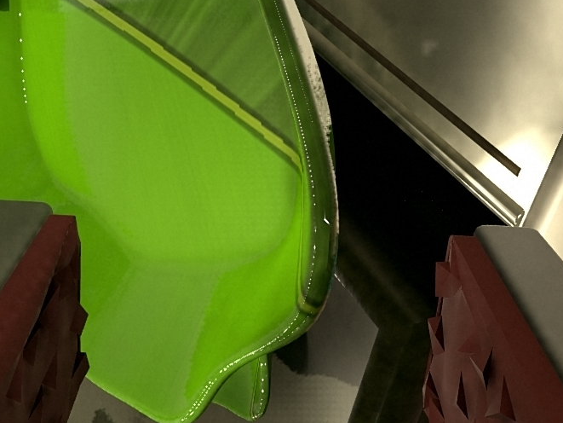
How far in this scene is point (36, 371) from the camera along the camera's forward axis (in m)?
0.056

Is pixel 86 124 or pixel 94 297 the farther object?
pixel 86 124

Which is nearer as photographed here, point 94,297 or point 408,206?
point 94,297

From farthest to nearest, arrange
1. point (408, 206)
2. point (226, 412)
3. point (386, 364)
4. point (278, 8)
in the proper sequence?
point (226, 412), point (408, 206), point (386, 364), point (278, 8)

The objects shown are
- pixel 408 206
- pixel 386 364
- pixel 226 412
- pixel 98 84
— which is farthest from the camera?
pixel 226 412

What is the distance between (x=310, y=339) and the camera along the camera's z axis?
11.10 inches

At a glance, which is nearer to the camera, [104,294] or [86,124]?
[104,294]

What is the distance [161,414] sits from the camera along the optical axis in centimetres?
14.3

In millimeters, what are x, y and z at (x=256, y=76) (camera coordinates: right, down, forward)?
(-4, -23, 139)

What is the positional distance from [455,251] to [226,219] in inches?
3.63

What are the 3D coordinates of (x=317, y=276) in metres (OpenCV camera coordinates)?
(0.004, 0.007, 0.091)

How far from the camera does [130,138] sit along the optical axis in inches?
7.84

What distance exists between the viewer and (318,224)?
8.9 centimetres

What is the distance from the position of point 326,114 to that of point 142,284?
9.1 centimetres

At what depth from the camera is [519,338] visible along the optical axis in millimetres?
54

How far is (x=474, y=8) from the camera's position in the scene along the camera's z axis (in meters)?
0.207

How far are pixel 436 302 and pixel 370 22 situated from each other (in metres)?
0.084

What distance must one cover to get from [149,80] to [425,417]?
15.3cm

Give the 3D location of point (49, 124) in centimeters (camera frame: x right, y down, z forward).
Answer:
(-7.5, -2.8, 26.6)

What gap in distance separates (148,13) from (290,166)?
0.066 m

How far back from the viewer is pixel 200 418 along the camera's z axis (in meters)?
0.378

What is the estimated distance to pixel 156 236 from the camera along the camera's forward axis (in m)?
0.191

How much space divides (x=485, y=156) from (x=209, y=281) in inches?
3.40
